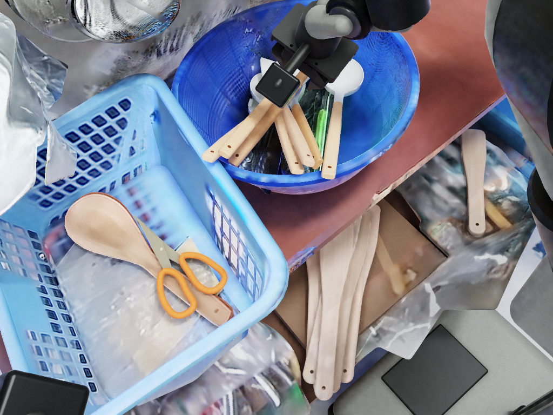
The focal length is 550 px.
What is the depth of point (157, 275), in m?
0.76
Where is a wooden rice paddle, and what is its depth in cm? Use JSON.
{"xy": [101, 227], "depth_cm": 82.4}
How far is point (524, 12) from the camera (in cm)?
18.0
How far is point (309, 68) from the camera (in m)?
0.72
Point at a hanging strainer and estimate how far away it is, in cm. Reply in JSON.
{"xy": [87, 14], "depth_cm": 62.1}
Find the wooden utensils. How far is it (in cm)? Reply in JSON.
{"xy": [337, 252], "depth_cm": 115.7}
